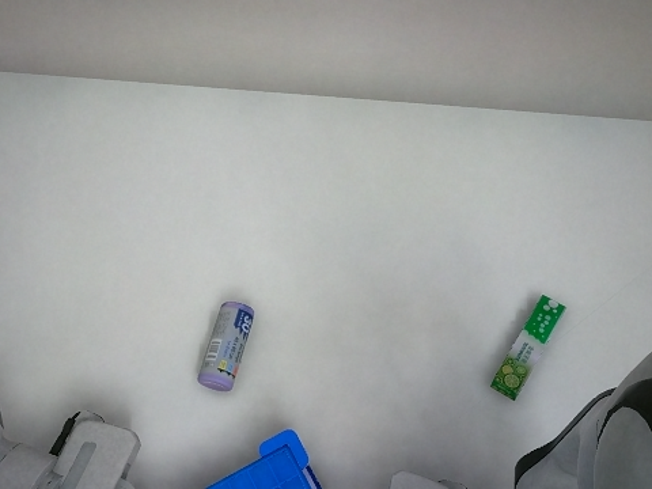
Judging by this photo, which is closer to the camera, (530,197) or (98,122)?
(530,197)

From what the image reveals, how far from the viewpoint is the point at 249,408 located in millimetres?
910

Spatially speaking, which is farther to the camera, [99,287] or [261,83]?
[261,83]

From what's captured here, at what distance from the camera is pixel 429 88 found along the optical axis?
3.671 feet

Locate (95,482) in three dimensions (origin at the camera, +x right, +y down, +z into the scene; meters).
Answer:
(-0.256, 0.265, 0.773)

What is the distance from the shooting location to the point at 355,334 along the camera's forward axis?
37.70 inches

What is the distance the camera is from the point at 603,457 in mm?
315

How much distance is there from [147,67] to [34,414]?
1.891 feet

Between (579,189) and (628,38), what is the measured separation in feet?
0.713

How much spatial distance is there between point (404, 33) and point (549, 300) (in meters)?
0.426

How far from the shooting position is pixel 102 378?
3.053 feet

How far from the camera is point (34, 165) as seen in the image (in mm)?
1104

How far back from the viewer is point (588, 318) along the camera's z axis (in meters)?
0.966

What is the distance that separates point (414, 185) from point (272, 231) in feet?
0.744

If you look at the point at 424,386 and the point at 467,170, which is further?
the point at 467,170

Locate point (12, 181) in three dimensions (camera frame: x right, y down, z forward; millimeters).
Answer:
(-493, -100, 1089)

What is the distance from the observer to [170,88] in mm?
1177
